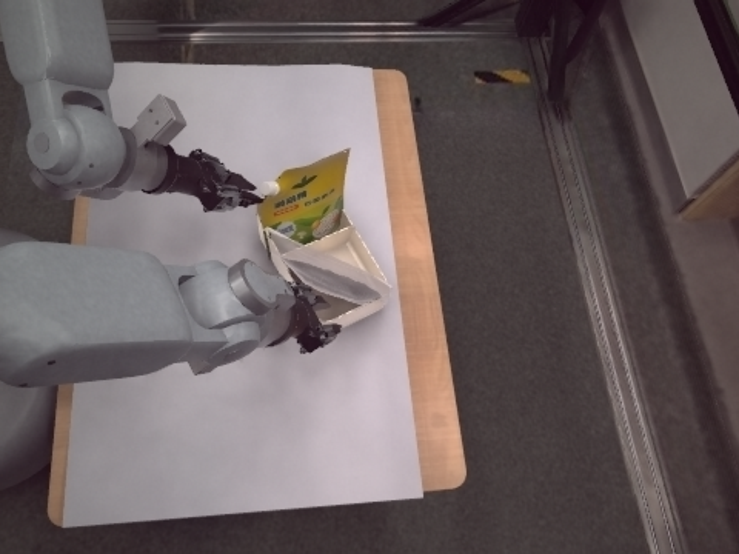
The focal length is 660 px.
Need depth of the point at column 685, row 276 from the camera.
6.2 feet
What's the distance to the point at column 701, row 516 from the camera position?
5.3 feet
Is the point at column 247, row 30 less than 3.6 feet away from where the picture was taken?
no
Taking depth into account, what's the distance between the point at column 362, row 100 and the point at column 531, row 280?
2.7 feet
The point at column 531, row 280 is how far from the camera?
6.0 feet
Please compare the point at column 684, row 311 and the point at column 362, row 100 and say which is nearer to the camera.
the point at column 362, row 100
Looking at this photo, what's the depth of the point at column 233, row 297?
2.1 feet
Now find how far the point at column 701, row 516 is from the point at column 233, row 297.
4.8 feet
